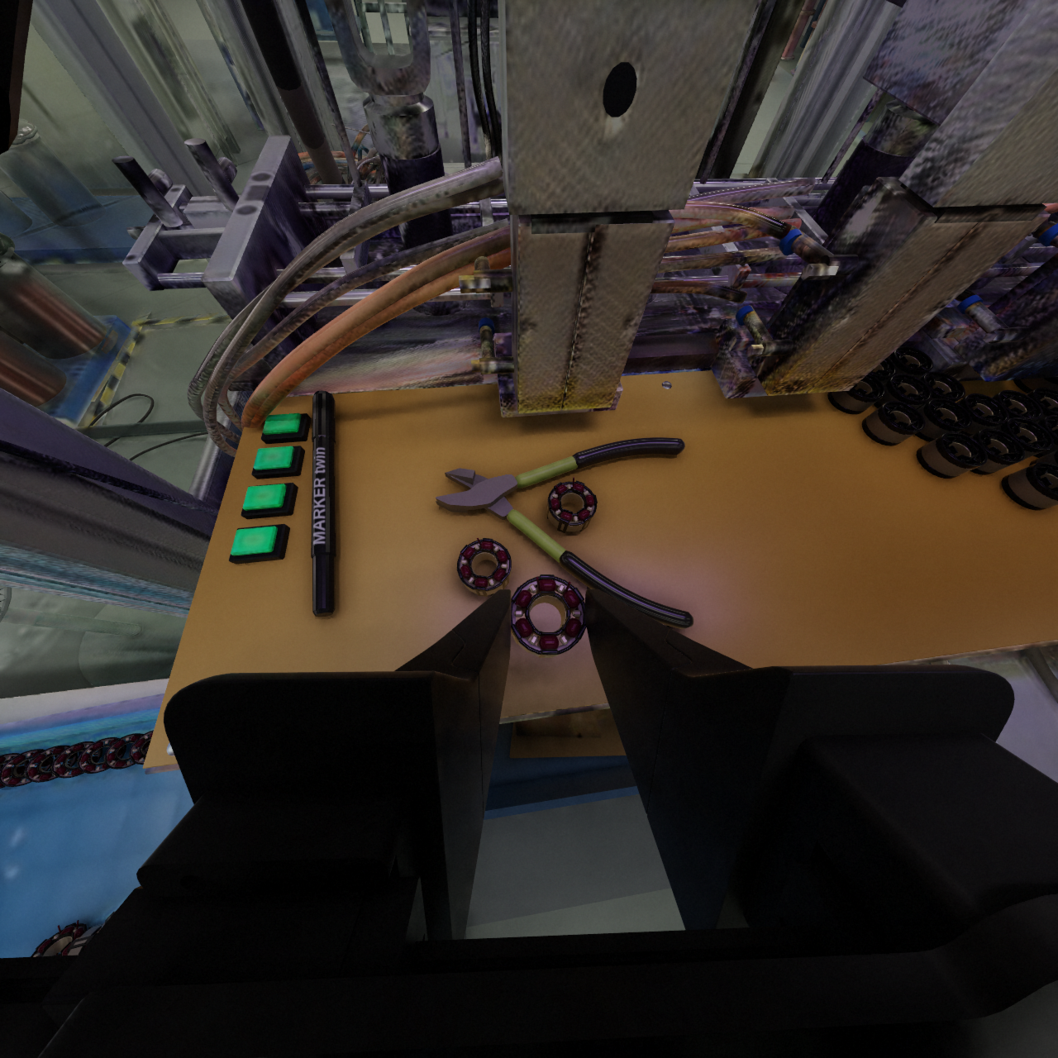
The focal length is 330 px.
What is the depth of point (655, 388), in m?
0.23
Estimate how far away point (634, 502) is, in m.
0.19
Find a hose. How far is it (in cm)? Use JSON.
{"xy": [322, 155], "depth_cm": 32.9}
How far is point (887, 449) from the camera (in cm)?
21.5
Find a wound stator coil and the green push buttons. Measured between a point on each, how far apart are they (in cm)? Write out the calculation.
Wound stator coil: pixel (572, 629), depth ~ 10.7 cm
Green push buttons: pixel (270, 537), depth ~ 16.7 cm
Difference across the image ~ 14.9 cm
Depth difference = 16.7 - 10.7 = 6.0 cm
Total distance = sqrt(difference across the image**2 + depth difference**2) = sqrt(14.9**2 + 6.0**2) = 16.1 cm
